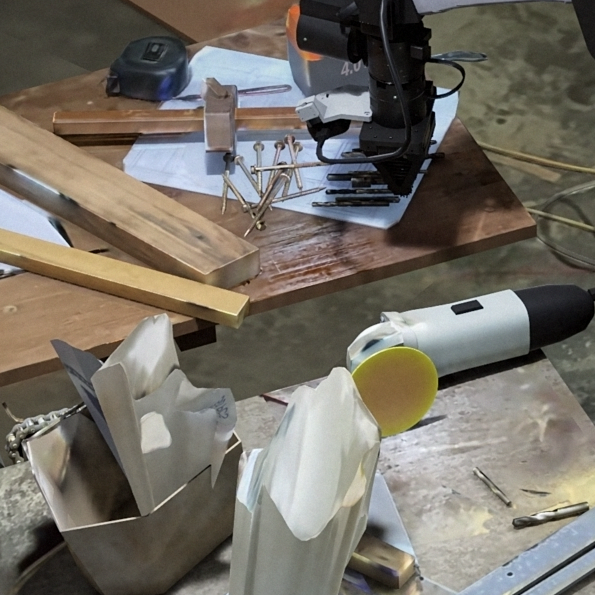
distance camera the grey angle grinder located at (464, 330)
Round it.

About 9 ft.

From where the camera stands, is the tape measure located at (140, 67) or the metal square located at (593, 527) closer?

The metal square.

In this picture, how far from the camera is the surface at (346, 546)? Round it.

About 8 ft.

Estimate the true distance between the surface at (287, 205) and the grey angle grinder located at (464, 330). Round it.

About 1 ft.

